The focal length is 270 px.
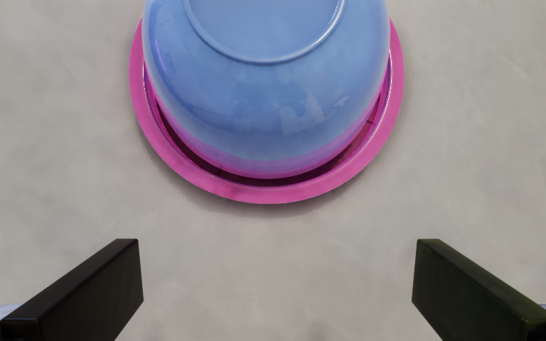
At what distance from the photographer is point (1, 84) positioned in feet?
0.623

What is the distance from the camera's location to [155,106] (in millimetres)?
181

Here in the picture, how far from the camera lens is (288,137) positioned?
0.129 meters

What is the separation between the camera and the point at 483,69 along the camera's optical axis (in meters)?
0.191

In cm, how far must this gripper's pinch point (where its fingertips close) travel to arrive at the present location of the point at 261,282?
8.7

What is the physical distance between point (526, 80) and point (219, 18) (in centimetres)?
21.2

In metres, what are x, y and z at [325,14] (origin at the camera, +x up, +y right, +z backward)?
(0.065, 0.022, -0.114)

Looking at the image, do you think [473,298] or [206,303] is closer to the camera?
[473,298]

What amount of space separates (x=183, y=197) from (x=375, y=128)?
13.0 cm

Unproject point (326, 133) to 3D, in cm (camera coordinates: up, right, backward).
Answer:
(1.8, 2.6, -13.5)

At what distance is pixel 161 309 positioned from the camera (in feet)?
0.565

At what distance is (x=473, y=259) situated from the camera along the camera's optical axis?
6.91 inches

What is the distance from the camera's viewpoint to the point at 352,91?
125 millimetres

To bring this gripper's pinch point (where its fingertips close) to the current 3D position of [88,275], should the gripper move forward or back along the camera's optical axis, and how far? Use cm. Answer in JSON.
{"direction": "back", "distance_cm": 3.6}

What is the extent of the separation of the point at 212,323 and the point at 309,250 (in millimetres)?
76

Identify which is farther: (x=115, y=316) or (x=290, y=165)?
(x=290, y=165)

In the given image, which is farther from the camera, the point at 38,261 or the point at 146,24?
the point at 38,261

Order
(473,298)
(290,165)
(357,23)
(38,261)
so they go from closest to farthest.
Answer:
(473,298) → (357,23) → (290,165) → (38,261)

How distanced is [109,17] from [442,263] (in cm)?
24.3

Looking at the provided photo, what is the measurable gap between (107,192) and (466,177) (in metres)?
0.237

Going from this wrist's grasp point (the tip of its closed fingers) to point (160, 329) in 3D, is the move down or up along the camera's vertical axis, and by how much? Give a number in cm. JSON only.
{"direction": "down", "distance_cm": 7.1}

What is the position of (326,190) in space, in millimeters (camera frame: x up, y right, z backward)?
(-12, 32, -163)

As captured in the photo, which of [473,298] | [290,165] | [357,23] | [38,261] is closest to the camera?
[473,298]

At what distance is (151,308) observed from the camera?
17.2cm

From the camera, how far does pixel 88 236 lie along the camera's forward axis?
0.178 m

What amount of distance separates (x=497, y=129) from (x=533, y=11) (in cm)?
9.3

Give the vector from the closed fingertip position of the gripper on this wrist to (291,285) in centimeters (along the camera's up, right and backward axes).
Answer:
(-4.5, 0.9, -7.5)
